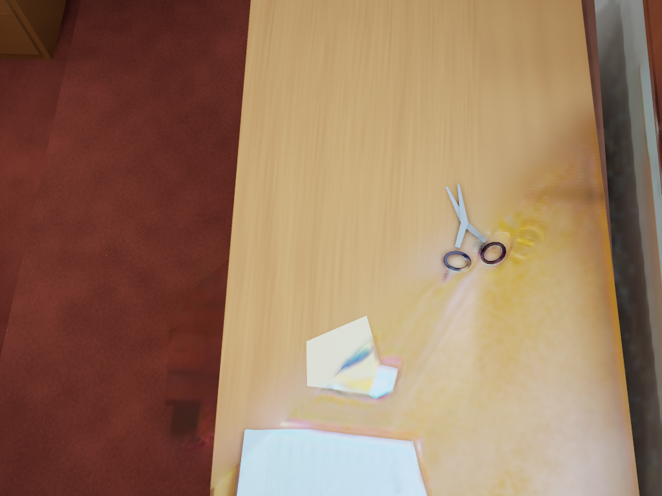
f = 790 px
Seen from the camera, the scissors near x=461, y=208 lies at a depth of 5.1 feet.
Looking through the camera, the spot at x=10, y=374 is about 7.2 feet away.
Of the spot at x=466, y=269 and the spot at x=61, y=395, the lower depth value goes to the spot at x=466, y=269.
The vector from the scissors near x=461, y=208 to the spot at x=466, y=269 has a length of 0.4 feet.
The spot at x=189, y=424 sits 7.0 feet from the camera.
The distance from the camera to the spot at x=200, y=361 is 7.2 feet.
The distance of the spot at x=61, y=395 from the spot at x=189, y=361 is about 1.2 feet.
